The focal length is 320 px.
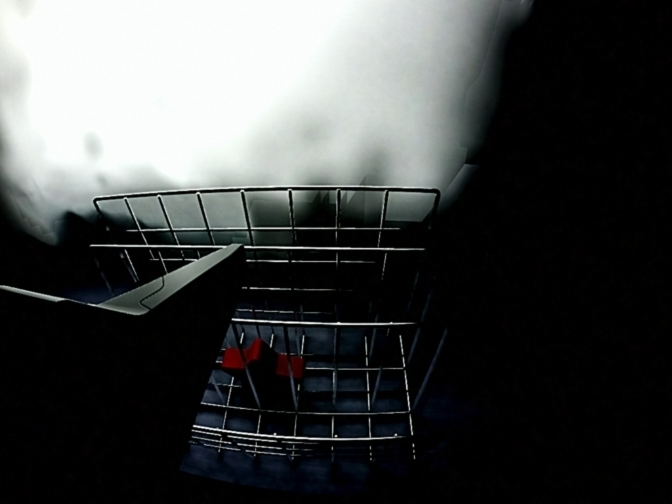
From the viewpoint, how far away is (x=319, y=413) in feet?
0.74

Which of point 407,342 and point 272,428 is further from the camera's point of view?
point 407,342

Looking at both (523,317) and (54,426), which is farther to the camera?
(523,317)

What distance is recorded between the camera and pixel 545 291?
7.2cm

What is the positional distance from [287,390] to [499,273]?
0.617 feet

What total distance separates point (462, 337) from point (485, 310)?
0.05m

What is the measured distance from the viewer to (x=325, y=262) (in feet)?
0.72

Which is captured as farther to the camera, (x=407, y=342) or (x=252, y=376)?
(x=407, y=342)

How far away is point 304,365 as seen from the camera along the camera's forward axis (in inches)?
8.61

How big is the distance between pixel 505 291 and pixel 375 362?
0.652 ft

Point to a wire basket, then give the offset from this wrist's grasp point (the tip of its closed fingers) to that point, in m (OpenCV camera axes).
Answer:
[409, 439], offset (0.024, 0.084, 0.020)

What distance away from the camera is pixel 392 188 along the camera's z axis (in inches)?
7.15

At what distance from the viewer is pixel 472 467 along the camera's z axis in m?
0.19

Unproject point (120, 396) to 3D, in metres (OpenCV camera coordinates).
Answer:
(-0.041, 0.028, 0.047)

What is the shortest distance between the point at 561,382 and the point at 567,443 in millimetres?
16

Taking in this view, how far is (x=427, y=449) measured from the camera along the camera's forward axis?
20.7 centimetres

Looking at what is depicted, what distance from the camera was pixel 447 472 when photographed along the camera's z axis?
0.19 metres

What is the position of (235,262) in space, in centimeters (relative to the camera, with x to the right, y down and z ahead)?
(-3.2, 0.3, 9.7)
